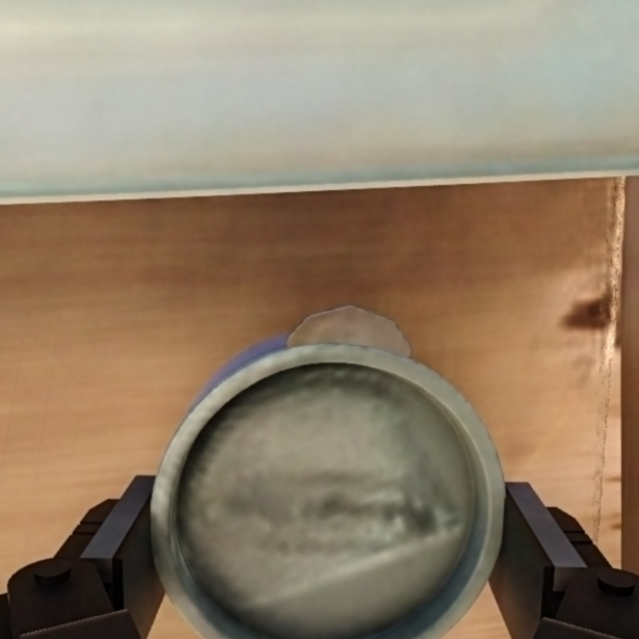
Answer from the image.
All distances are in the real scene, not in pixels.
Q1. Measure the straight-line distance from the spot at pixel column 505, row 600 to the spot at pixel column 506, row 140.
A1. approx 8.6 centimetres

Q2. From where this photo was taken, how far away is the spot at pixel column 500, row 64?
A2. Depth: 9.3 centimetres.

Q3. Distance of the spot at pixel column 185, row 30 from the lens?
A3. Roughly 8.7 centimetres from the viewpoint.

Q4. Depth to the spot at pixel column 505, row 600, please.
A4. Approximately 13.5 centimetres.

